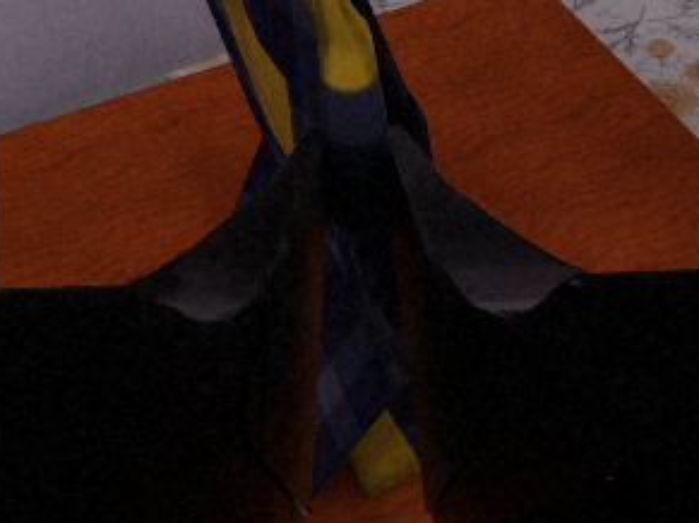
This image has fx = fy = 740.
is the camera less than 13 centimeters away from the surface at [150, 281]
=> yes
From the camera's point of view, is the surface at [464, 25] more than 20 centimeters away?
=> yes
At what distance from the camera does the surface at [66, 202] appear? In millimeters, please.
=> 410 millimeters
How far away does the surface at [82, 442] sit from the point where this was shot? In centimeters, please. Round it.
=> 3 centimeters
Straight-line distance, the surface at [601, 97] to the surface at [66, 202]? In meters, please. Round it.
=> 0.30 meters
